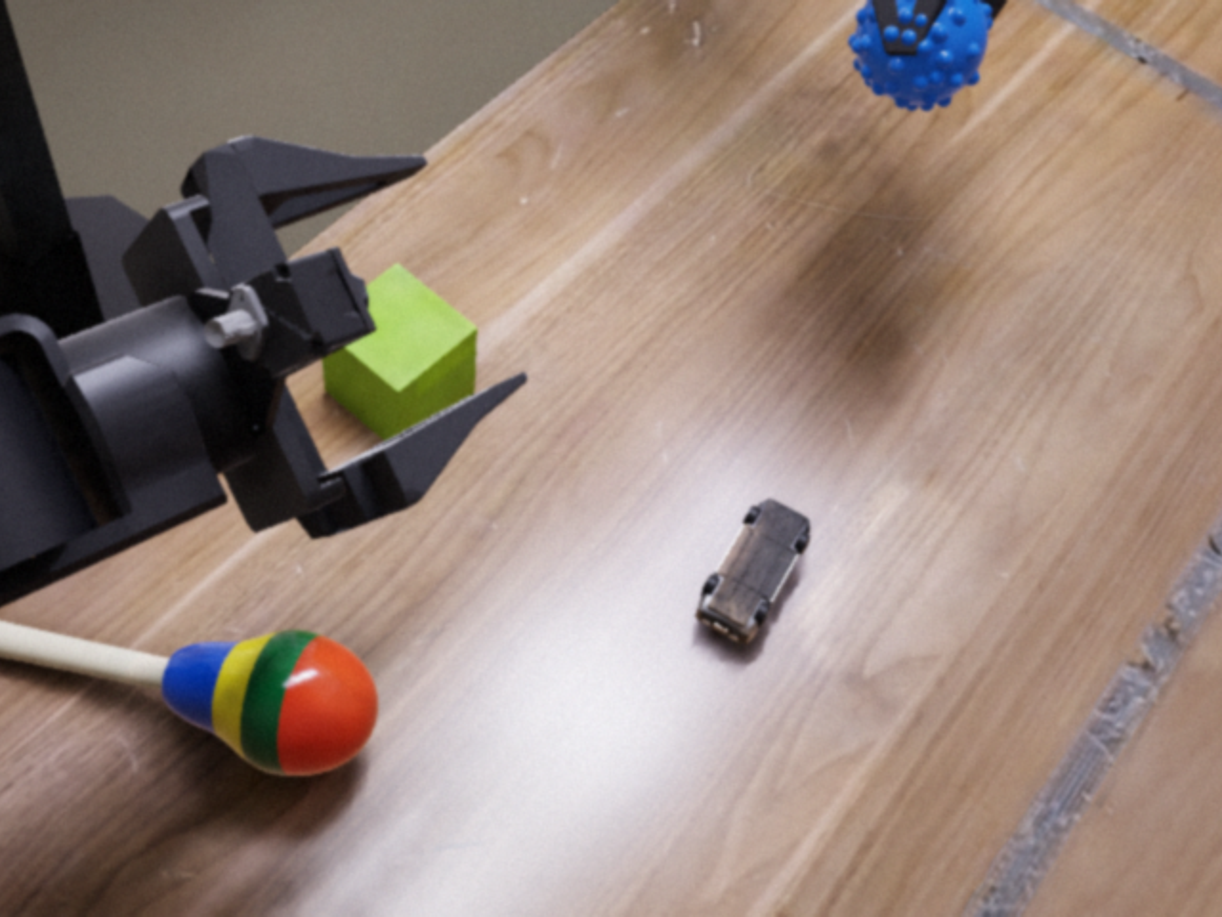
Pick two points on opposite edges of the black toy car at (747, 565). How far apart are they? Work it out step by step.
Physical size ≈ 3.0 cm
Opposite edges: (725, 553), (782, 585)
Size in pixels = √((782 − 725)² + (585 − 553)²) = 65 px
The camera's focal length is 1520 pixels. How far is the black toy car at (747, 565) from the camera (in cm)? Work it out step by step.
Depth = focal length × physical size ÷ size in pixels = 1520 × 3.0 ÷ 65 = 70.2 cm
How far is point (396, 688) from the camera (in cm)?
67.5
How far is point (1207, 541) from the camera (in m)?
0.761
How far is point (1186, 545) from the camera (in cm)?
75.9
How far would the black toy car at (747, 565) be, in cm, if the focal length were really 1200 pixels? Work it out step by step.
Depth = focal length × physical size ÷ size in pixels = 1200 × 3.0 ÷ 65 = 55.4 cm
